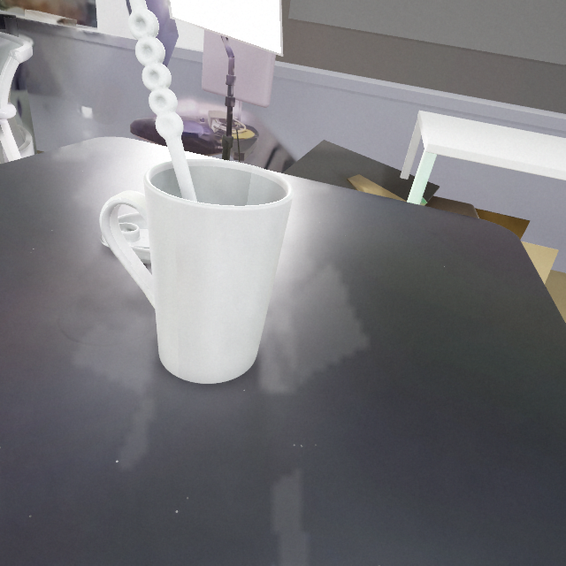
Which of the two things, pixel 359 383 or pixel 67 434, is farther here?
pixel 359 383

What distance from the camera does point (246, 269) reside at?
23.1cm

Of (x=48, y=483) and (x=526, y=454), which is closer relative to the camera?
(x=48, y=483)

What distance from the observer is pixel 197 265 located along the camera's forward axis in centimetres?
22.3

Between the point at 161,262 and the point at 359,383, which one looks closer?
the point at 161,262

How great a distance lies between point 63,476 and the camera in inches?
8.21

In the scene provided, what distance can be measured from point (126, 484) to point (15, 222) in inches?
12.87

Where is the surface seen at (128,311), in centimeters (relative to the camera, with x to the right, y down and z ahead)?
(-12.1, 2.2, 32.6)

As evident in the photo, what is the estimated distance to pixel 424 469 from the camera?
243 mm

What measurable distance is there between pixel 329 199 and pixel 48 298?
408 mm

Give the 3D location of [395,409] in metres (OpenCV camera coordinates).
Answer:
(0.076, 0.085, 0.280)

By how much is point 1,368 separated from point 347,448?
0.219 metres

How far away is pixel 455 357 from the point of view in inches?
13.28

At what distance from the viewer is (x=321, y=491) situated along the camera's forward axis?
222 millimetres

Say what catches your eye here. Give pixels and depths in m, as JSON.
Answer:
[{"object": "bottle brush", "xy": [173, 126], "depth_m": 0.233}, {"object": "white mug", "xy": [228, 258], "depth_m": 0.222}]

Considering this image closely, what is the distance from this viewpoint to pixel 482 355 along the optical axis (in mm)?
345

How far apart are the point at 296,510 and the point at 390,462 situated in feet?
0.215

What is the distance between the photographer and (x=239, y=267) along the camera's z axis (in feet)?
0.748
